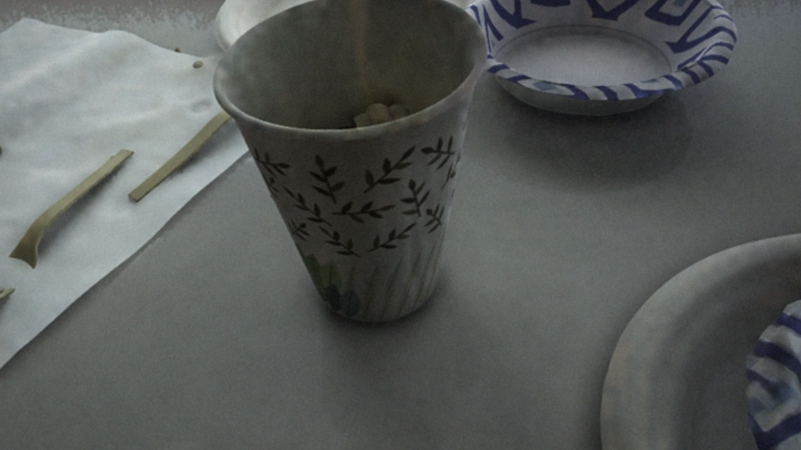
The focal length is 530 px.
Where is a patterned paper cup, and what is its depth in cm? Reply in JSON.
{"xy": [343, 44], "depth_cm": 21.4}
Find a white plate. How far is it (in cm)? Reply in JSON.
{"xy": [652, 376], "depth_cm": 19.4}
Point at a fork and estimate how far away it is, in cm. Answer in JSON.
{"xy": [28, 247], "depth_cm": 30.1}
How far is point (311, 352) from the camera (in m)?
0.24
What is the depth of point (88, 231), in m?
0.31
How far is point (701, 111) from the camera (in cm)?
30.6
